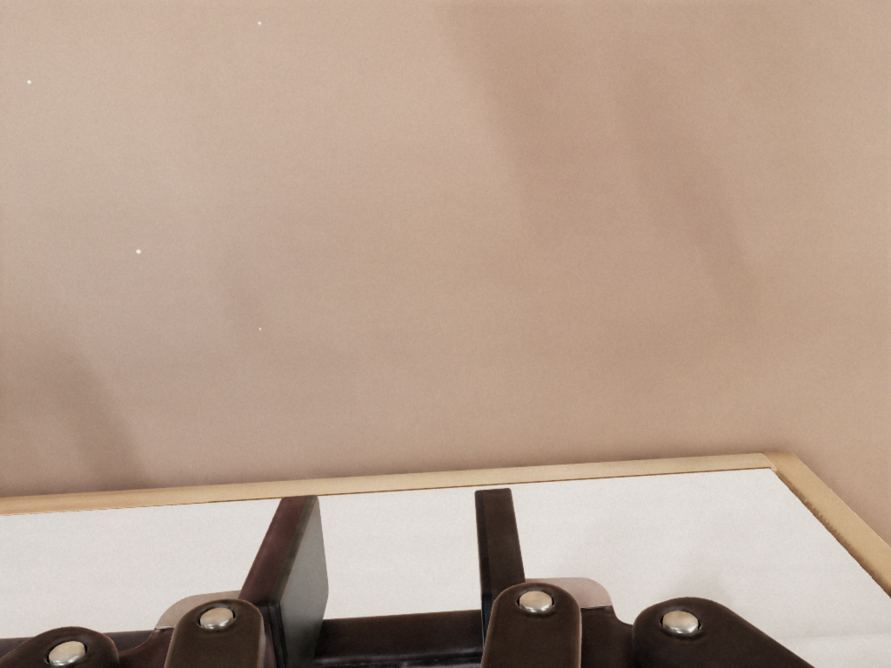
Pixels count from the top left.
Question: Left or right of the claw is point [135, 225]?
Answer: left

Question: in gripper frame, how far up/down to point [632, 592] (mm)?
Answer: 45 down

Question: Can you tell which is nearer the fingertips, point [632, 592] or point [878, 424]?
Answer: point [632, 592]

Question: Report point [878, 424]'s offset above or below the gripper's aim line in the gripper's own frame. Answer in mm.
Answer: 32 down

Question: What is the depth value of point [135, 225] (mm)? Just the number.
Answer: 290

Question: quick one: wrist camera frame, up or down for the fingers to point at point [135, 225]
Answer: up

